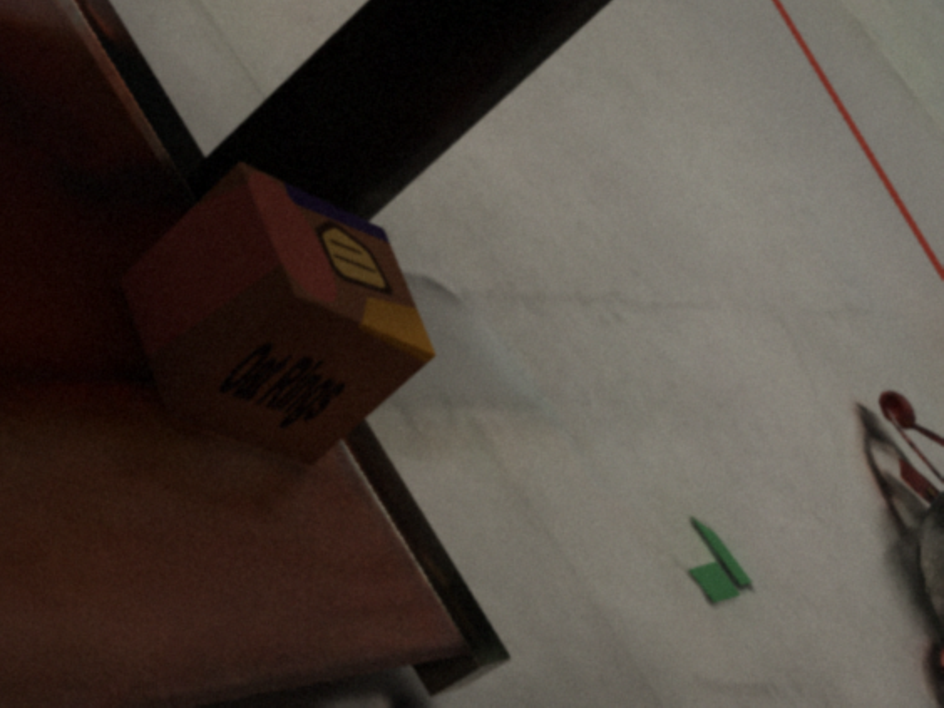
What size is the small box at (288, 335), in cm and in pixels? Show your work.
Physical span: about 10.8 cm
Opposite edges: (179, 222), (367, 416)
Span in pixels = sqrt((367 - 179)^2 + (416 - 222)^2) = 270 px
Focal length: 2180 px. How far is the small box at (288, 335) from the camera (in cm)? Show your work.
Depth = focal length * physical span / span in pixels = 2180 * 10.8 / 270 = 87.2 cm
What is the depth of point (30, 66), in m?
0.950
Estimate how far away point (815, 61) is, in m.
2.357
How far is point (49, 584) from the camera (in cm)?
71.8
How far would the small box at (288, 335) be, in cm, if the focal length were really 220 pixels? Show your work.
Depth = focal length * physical span / span in pixels = 220 * 10.8 / 270 = 8.8 cm
